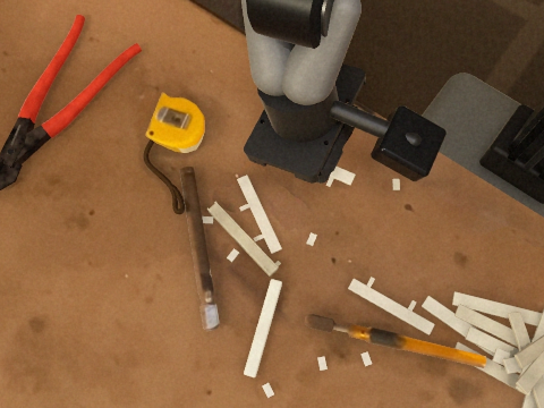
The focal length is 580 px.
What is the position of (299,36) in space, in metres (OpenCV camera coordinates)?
(0.018, -0.107, 0.375)

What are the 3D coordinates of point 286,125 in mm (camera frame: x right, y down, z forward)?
(11, -59, 437)

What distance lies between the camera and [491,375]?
532 millimetres

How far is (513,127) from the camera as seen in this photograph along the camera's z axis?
1.167m

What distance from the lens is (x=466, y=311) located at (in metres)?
0.546

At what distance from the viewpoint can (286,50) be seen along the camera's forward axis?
0.404m

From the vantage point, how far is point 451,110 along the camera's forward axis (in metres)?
1.277

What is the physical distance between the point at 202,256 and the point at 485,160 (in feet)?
2.721

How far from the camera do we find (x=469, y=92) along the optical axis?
129.0 cm

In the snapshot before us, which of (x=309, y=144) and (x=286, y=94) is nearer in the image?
(x=286, y=94)

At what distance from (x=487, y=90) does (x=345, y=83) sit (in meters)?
0.936

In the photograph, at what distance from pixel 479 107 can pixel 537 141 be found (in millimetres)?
232

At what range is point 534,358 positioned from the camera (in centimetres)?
51.6

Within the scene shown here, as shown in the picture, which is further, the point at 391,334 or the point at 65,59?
the point at 65,59

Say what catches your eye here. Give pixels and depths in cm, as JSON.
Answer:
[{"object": "white strip", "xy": [244, 186], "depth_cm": 59.5}, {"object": "red handled cutting pliers", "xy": [9, 155], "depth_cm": 59.9}, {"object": "yellow tape measure", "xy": [181, 115], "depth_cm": 59.7}, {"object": "brown rod", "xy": [197, 243], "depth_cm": 56.5}]

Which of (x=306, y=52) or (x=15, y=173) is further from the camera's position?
(x=15, y=173)

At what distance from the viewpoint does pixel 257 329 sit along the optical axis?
1.787 feet

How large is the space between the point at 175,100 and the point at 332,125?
214 millimetres
